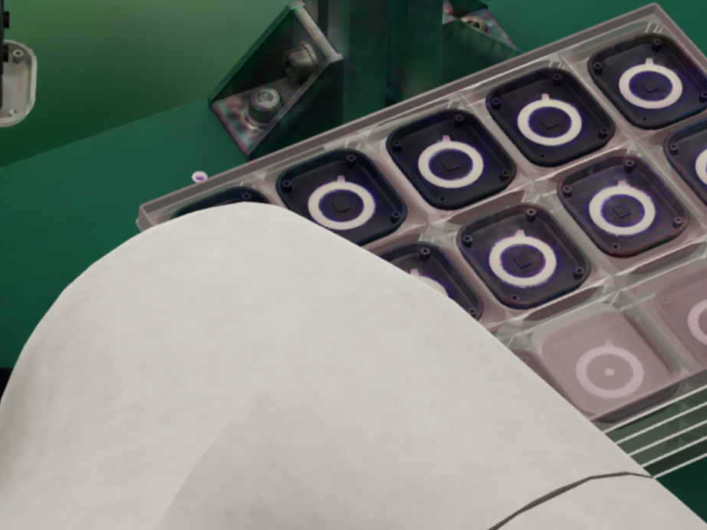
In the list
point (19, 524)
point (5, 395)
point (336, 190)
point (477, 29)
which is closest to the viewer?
point (19, 524)

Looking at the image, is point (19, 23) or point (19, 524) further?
point (19, 23)

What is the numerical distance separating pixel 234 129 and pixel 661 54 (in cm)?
16.3

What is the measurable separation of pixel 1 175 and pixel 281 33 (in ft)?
0.388

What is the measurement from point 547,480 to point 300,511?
50mm

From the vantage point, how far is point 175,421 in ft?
2.060

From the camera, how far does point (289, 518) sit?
61.7 centimetres

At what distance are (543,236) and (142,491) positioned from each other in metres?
0.545

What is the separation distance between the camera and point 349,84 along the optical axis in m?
1.212

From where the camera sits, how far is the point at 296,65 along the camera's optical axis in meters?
1.215

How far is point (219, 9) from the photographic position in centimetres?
128.7

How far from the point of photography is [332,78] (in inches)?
47.59

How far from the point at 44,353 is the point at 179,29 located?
617 mm

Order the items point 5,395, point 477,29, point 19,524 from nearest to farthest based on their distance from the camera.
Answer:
1. point 19,524
2. point 5,395
3. point 477,29

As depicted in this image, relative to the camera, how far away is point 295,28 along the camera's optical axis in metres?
1.227

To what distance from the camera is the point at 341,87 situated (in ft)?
3.986

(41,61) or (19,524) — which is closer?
(19,524)

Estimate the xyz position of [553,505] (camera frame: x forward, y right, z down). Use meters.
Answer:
(0.626, 0.039, 0.046)

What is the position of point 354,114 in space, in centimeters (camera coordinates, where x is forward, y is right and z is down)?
(122.4, 0.0, -5.7)

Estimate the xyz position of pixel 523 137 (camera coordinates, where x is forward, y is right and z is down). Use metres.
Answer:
(1.174, 0.061, -0.046)

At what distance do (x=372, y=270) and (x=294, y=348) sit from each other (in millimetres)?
38

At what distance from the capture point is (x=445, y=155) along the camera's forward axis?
3.828 ft
